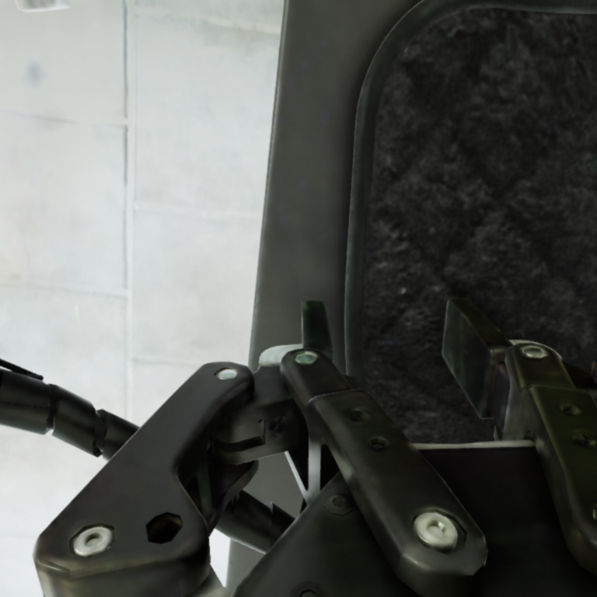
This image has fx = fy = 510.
<question>Determine whether the spot at pixel <574, 16> is within 200 mm of the end-effector fingertips. True or false?</question>
<answer>true</answer>
<question>Estimate the distance from the fingertips to the spot at pixel <338, 283>.</question>
<answer>22 mm</answer>
<question>What distance is the spot at pixel <255, 345> from the camera at?</question>
<answer>188 mm</answer>
<question>Aligning with the spot at pixel <255, 345>. Lateral correction? Vertical correction?</question>
<answer>left by 41 mm, down by 15 mm</answer>
